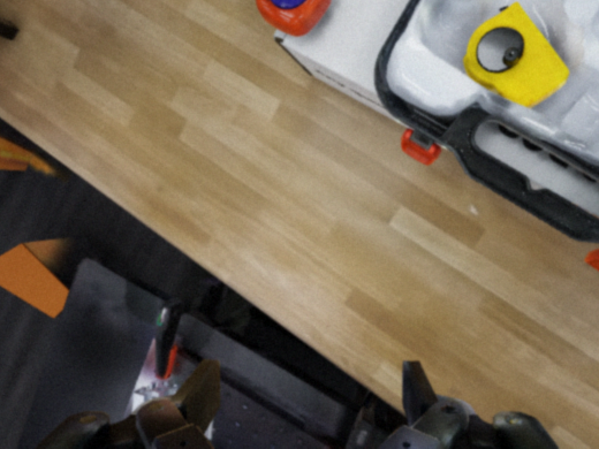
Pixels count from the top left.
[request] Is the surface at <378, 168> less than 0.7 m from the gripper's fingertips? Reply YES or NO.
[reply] YES
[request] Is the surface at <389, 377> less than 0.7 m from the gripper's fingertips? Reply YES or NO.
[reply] YES
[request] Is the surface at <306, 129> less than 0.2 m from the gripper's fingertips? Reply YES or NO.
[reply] NO
